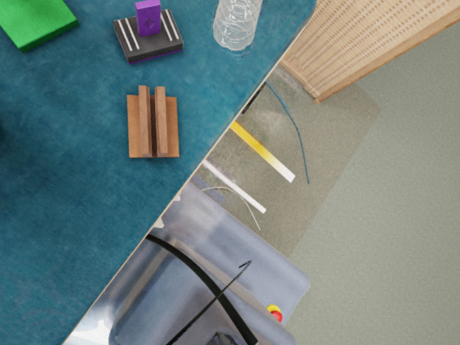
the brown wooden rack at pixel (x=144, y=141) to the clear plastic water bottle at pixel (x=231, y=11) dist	8.4 inches
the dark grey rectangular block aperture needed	3.4 inches
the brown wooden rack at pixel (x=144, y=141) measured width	2.8 inches
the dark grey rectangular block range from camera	12.7 inches
